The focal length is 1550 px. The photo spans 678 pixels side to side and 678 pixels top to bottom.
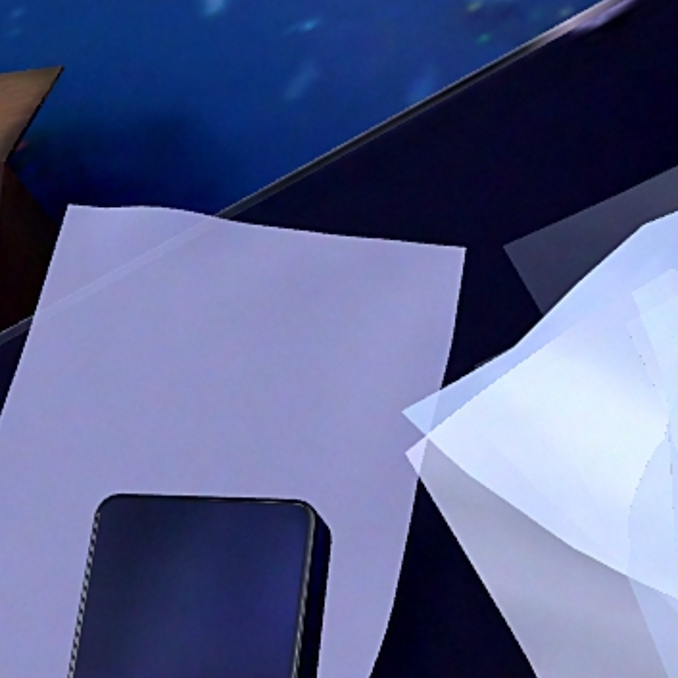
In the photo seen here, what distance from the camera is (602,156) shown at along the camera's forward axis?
1.524ft

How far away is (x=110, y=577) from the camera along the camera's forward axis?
420mm

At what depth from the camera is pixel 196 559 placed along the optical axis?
417 mm

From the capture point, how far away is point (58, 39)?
4.821ft

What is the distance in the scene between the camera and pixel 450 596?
1.378ft

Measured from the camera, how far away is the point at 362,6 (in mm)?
1403

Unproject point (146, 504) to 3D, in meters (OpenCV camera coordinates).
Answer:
(-0.053, 0.046, 0.427)

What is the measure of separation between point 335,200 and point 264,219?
0.023 m

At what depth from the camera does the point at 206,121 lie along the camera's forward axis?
54.77 inches

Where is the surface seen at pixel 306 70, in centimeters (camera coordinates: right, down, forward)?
(-2.9, -23.8, 138.9)

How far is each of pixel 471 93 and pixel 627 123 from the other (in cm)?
4.9

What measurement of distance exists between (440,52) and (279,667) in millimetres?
1025

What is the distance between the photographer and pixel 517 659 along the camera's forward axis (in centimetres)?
40.9

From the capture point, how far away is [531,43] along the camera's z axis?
1.599ft

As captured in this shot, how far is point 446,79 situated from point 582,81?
2.908ft

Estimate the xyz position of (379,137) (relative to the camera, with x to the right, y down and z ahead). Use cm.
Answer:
(1.2, -6.2, 48.5)
